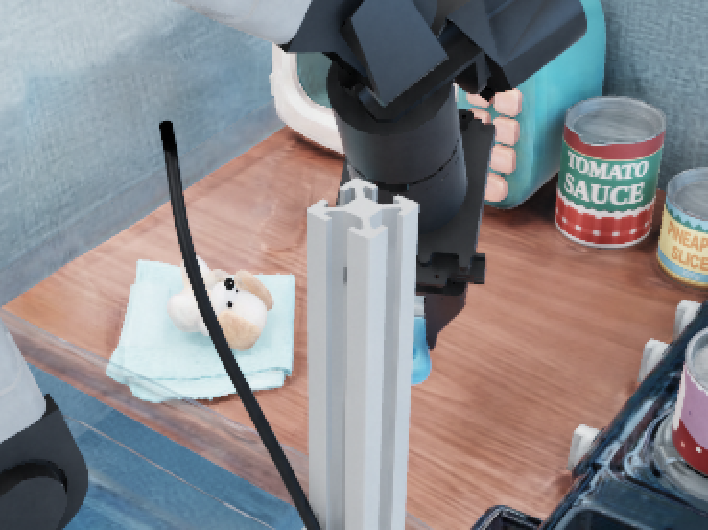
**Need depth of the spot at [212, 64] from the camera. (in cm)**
The depth is 120.0 cm.

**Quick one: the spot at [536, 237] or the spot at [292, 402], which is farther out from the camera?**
Probably the spot at [536, 237].

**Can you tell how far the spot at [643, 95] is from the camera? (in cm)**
Somewhere near 104.1 cm.

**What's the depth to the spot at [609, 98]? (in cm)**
Maybe 100.1 cm.

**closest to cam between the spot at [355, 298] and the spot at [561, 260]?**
The nearer one is the spot at [355, 298].

